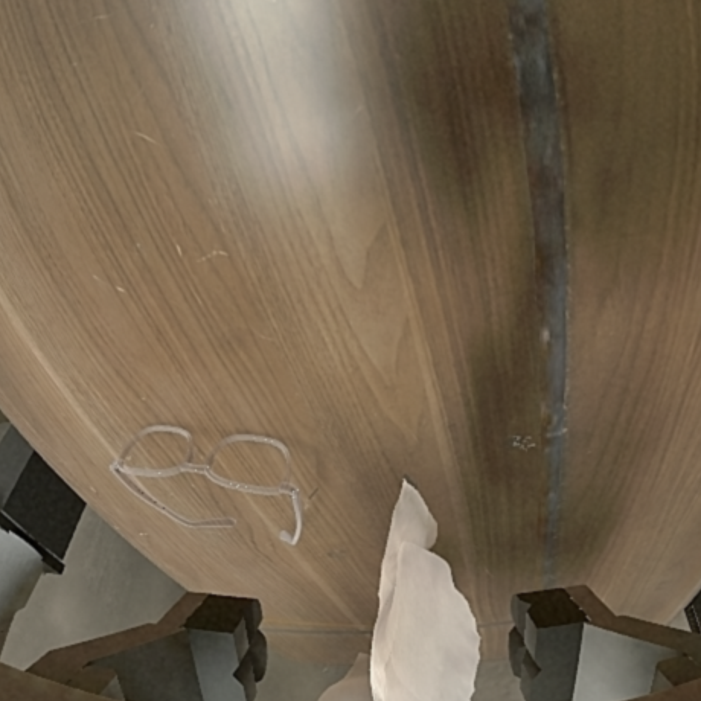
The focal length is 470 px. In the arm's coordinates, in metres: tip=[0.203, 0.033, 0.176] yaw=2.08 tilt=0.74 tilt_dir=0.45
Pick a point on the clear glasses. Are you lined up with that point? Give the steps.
Clear glasses: at (256, 473)
Going straight down, the gripper lands at: (404, 227)
Gap right in the image ~ -0.096 m
Gap up in the image ~ -0.156 m
Image right, in the arm's axes = (cos(yaw), sin(yaw)) = (cos(2.08), sin(2.08)) = (-0.487, 0.873)
Image up, in the arm's axes = (-sin(yaw), cos(yaw)) = (-0.873, -0.487)
Move = gap right * image right + gap up * image up = -0.096 * (-0.487, 0.873) + (-0.156) * (-0.873, -0.487) = (0.183, -0.008) m
Goal = tip + move = (0.203, 0.033) + (0.183, -0.008) = (0.386, 0.025) m
Distance to move = sqrt(0.183**2 + (-0.008)**2) = 0.183 m
Lined up (within 0.02 m)? 0.183 >= 0.02, so no
